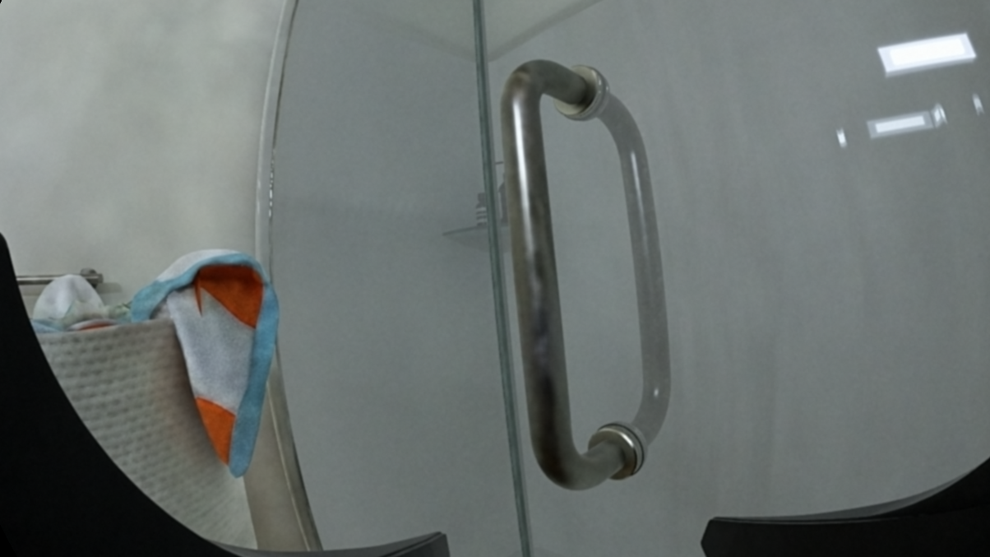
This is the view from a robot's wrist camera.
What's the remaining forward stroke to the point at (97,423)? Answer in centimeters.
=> 6.9 centimeters
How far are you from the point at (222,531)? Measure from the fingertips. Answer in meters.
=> 0.419 meters
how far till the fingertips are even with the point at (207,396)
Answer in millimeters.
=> 167 millimeters
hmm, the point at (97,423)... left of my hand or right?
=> left
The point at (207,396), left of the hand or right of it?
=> left
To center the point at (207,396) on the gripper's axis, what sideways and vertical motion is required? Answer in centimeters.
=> left: 29.9 centimeters, then down: 7.4 centimeters
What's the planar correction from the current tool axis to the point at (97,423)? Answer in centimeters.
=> left: 35.4 centimeters, then down: 6.3 centimeters
